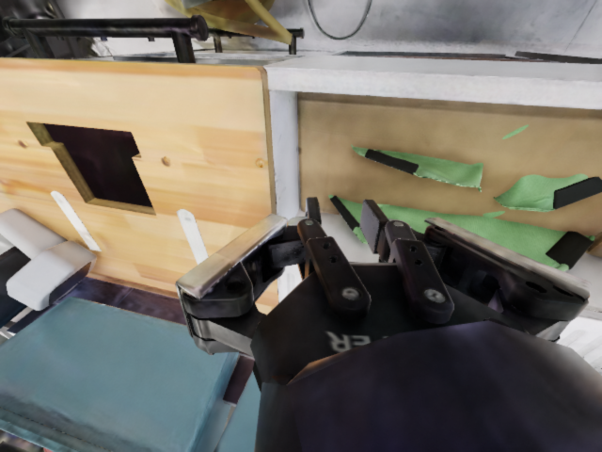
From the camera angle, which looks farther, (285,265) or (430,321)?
(285,265)

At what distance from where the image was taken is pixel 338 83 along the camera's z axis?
5.90 inches

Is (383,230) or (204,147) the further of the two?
(204,147)

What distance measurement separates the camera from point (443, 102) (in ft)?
0.671

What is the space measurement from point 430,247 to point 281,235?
0.074m

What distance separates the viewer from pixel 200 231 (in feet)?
0.811

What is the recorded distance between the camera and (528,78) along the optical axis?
12.8cm

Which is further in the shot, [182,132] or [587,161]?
[587,161]

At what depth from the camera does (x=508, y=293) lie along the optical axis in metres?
0.086

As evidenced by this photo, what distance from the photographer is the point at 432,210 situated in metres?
0.273

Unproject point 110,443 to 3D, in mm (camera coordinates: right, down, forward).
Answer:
(-152, 174, 193)

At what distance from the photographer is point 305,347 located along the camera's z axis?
64mm

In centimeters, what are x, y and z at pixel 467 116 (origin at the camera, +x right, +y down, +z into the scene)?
(14.2, -9.4, 20.6)

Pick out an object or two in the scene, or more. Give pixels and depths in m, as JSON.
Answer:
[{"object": "light gray block", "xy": [48, 262], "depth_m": 0.277}]

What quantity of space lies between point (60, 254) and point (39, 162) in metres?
0.110

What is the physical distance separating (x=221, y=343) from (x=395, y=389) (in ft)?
0.225

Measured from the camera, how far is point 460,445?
2.7 cm
